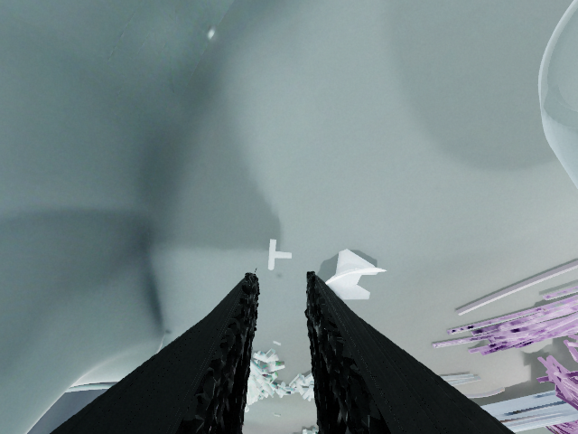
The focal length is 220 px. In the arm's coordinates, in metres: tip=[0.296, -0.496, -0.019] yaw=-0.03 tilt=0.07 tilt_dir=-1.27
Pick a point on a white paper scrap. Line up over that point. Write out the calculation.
White paper scrap: at (349, 263)
Going straight down, the gripper lands at: (280, 248)
Offset right in the image ≈ 0.036 m
Offset up in the image ≈ -0.006 m
Image right, in the arm's axes = (cos(yaw), sin(yaw)) = (cos(-0.03), sin(-0.03)) = (1.000, -0.030)
Image up, in the arm's axes = (-sin(yaw), cos(yaw)) = (0.030, 1.000)
Move = offset right × image right + offset up × image up = 0.036 × (1.000, -0.030) + (-0.006) × (0.030, 1.000) = (0.036, -0.007) m
Goal = tip + move = (0.296, -0.496) + (0.036, -0.007) = (0.332, -0.503) m
Length of the move = √(0.036² + (-0.007)²) = 0.037 m
Lined up before moving (within 0.02 m)? 0.037 ≥ 0.02, so no
